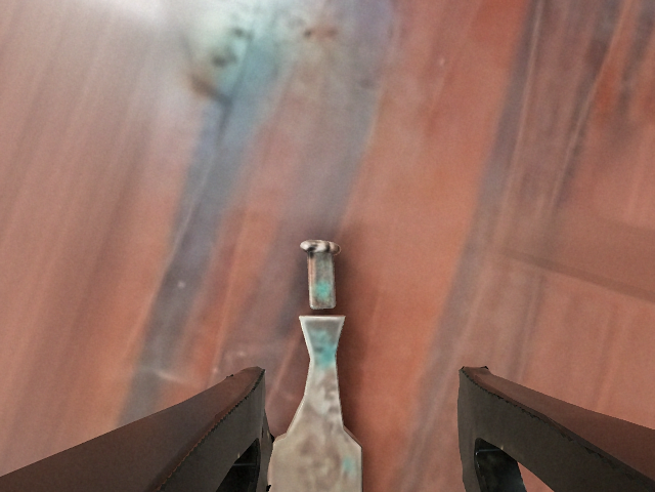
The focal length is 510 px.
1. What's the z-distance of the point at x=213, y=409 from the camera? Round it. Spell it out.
six centimetres
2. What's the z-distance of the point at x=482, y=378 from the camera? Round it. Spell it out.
nine centimetres
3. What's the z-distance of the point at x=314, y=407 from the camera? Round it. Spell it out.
fourteen centimetres
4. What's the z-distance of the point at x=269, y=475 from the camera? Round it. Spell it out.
fifteen centimetres
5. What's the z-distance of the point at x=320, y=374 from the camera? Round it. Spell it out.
fourteen centimetres
